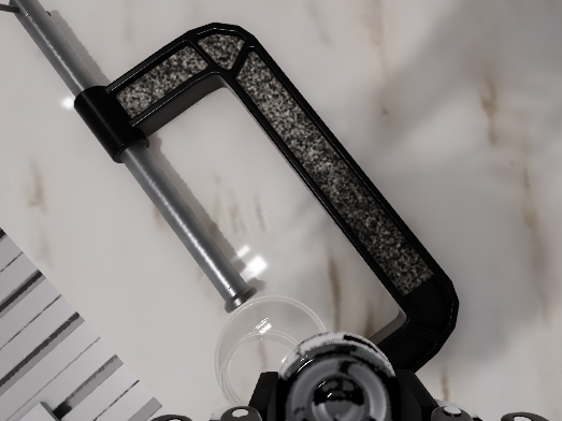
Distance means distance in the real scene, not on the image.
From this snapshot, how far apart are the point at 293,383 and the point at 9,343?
26.7 centimetres

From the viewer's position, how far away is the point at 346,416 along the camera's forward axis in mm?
139

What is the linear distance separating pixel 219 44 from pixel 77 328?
0.780 feet

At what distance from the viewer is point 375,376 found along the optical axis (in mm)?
138

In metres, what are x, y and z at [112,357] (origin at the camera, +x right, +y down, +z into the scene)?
(-0.128, 0.114, 0.291)

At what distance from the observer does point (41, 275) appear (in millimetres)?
313

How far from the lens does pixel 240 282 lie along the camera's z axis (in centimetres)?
25.4

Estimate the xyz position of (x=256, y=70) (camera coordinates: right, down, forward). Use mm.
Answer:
(-15, -98, 267)

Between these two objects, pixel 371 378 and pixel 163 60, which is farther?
pixel 163 60

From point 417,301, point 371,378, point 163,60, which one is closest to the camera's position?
point 371,378

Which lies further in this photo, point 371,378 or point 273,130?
point 273,130

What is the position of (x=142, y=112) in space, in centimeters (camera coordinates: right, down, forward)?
(-9.3, -6.7, 26.7)

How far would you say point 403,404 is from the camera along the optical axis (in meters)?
0.134

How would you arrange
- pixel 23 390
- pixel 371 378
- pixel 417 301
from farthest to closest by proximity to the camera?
pixel 23 390 > pixel 417 301 > pixel 371 378

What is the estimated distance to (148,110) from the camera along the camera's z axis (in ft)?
0.873

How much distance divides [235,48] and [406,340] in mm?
237

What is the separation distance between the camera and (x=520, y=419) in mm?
96

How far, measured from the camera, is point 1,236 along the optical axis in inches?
12.53

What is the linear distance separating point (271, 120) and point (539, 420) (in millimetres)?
222

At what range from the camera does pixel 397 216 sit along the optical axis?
246 mm

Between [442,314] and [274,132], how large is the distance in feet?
0.563

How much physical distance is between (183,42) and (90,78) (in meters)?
0.070

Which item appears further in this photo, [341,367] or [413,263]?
[413,263]
